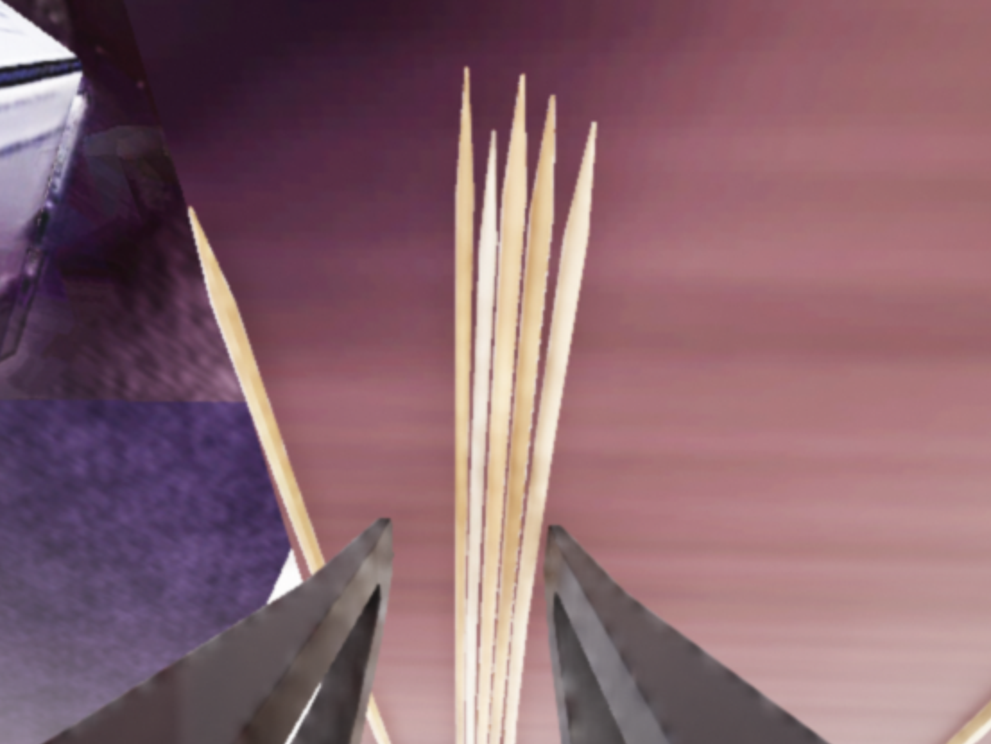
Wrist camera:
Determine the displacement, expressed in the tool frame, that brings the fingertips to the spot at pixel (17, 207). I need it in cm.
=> 32.5 centimeters to the left, 5.8 centimeters up, 26.2 centimeters forward
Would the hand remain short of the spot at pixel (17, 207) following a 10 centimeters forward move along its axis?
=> yep
